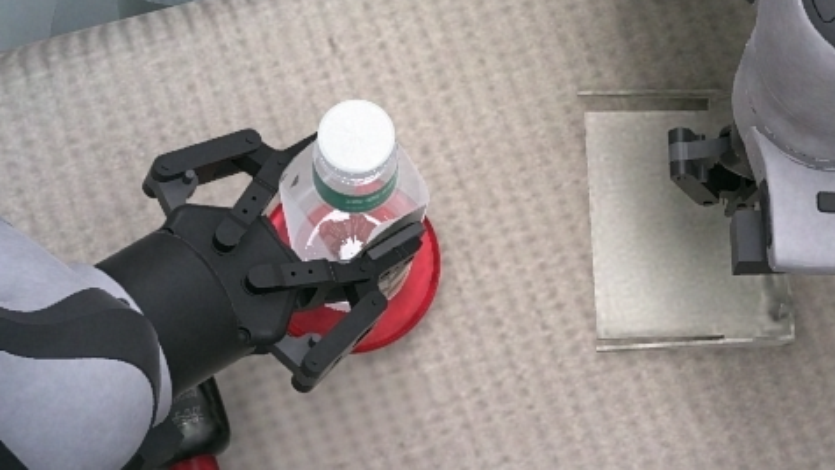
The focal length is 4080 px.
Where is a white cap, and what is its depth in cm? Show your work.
Position in the image: (367, 134)
Endpoints: (356, 100), (356, 180)
Size in pixels = 180 − 100 = 80 px
Physical size ≈ 3.8 cm
Distance = focal length × physical size ÷ size in pixels = 4080 × 3.8 ÷ 80 = 193.8 cm
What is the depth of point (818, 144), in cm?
188.3
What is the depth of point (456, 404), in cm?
212.4
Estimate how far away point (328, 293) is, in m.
2.014
